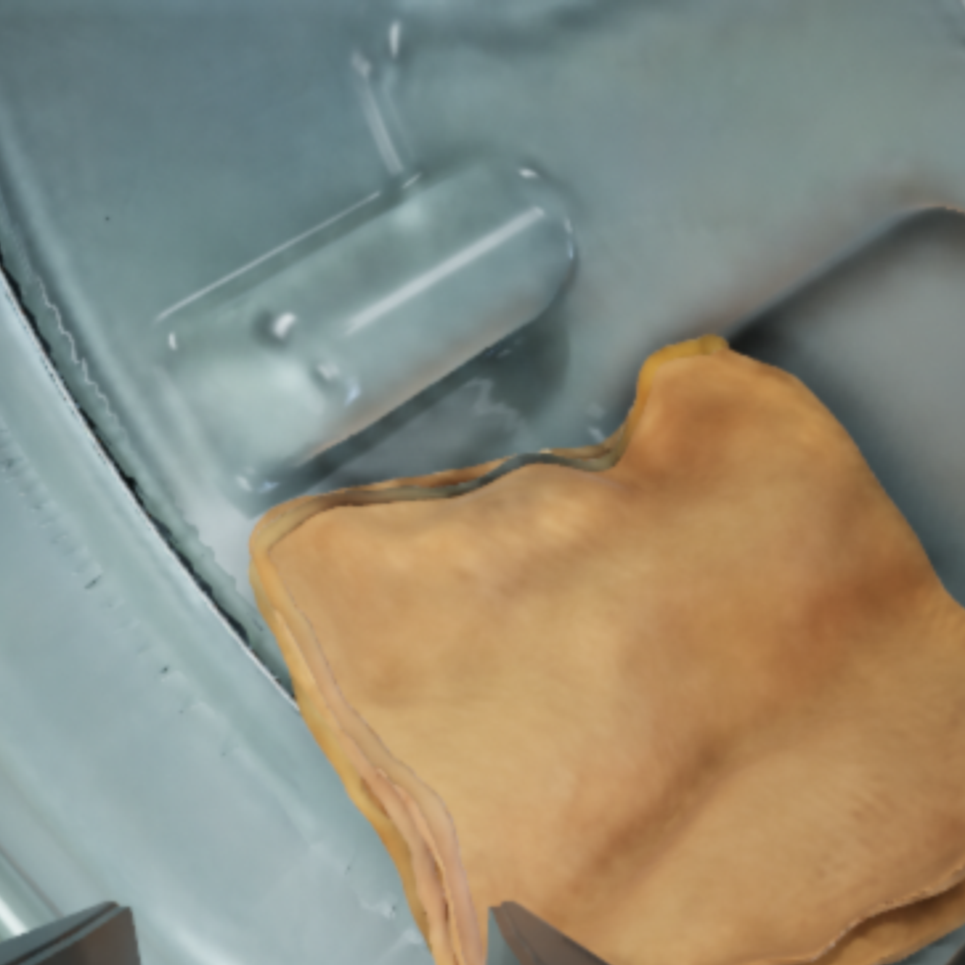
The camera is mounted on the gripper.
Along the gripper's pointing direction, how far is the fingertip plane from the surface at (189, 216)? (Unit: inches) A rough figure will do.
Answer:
Moving straight along its axis, the tool tip reaches the level of the surface at (189, 216) after 4 inches.
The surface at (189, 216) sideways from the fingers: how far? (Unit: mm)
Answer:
The arm's lateral step to align the jaws with the surface at (189, 216) is 24 millimeters to the left.
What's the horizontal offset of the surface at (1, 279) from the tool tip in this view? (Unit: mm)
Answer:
Lining my fingers up with the surface at (1, 279) takes a sideways move of 48 millimeters to the left.
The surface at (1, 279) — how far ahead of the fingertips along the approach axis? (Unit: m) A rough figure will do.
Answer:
Counting only the direction the gripper points, the surface at (1, 279) is ahead of the jaw tips by 0.09 meters.
